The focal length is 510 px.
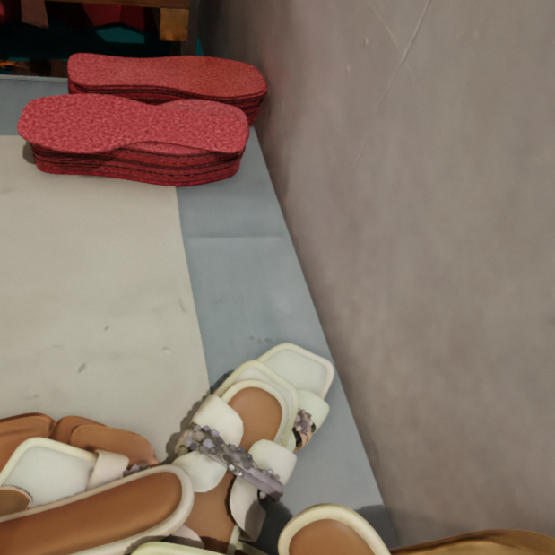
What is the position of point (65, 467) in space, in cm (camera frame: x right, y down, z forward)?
(-15.8, 14.1, 38.0)

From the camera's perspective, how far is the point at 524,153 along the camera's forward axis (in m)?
0.280

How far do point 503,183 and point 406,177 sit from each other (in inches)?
3.99

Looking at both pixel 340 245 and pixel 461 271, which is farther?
pixel 340 245

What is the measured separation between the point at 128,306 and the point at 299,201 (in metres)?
0.232

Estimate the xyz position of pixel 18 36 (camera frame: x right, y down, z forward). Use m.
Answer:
(-0.481, -0.447, 0.947)

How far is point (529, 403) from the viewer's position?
292 millimetres

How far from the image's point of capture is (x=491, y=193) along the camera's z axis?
0.306 metres

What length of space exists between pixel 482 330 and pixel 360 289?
16.3cm

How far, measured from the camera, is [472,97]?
0.315 meters

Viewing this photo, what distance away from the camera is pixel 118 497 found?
0.340 metres

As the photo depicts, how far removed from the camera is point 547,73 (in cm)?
26.2

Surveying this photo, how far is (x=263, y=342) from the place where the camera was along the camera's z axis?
0.525 metres

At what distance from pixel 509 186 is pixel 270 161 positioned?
17.45 inches

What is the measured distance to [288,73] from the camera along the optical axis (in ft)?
1.992

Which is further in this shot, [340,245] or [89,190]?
[89,190]

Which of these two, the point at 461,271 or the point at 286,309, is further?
the point at 286,309

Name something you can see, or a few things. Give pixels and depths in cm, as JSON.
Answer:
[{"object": "pink insole", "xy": [95, 123], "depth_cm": 55.8}]
